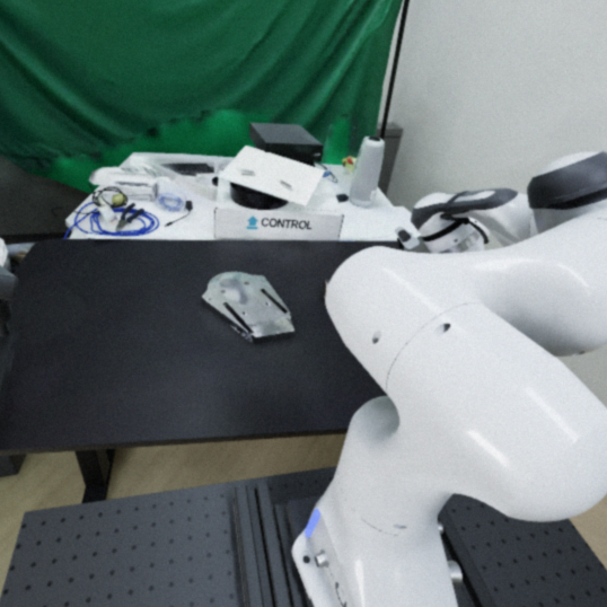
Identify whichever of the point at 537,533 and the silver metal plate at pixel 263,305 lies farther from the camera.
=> The silver metal plate at pixel 263,305
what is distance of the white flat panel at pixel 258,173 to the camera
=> 1290 millimetres
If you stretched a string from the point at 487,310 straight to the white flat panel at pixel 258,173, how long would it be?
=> 1092 millimetres
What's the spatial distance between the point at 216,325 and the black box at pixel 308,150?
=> 772 millimetres
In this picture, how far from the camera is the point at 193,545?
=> 596 millimetres
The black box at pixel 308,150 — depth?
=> 1399 millimetres
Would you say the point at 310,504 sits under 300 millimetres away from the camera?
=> No
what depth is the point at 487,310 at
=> 333 millimetres
